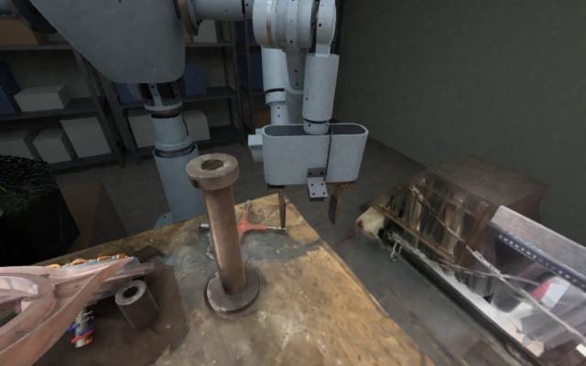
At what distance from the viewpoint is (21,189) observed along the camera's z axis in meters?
0.754

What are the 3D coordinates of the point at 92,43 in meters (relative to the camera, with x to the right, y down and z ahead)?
(-0.489, -0.340, 0.604)

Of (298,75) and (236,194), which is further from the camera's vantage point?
(236,194)

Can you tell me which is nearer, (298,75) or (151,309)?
(298,75)

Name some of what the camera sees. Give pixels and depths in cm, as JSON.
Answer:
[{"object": "tall brown metal tube", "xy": [241, 290], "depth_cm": 44.1}, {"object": "dark metal cylinder", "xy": [143, 315], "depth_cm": 38.0}, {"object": "red three-way socket wrench", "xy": [241, 225], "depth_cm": 58.0}]

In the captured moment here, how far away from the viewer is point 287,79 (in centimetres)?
40.4

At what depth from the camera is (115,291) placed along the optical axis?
389 mm

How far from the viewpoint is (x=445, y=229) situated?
1.241 m

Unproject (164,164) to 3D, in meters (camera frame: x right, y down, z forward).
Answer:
(-0.483, -0.071, 0.932)

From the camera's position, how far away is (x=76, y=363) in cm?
35.5

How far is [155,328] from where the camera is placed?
0.397 meters

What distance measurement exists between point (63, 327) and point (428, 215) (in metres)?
1.442

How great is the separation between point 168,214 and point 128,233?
1.911 ft

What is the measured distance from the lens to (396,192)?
4.832ft

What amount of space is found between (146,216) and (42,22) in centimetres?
155.4

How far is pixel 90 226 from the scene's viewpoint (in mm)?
1153

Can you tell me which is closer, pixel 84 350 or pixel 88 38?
pixel 84 350

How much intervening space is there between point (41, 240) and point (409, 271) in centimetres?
175.4
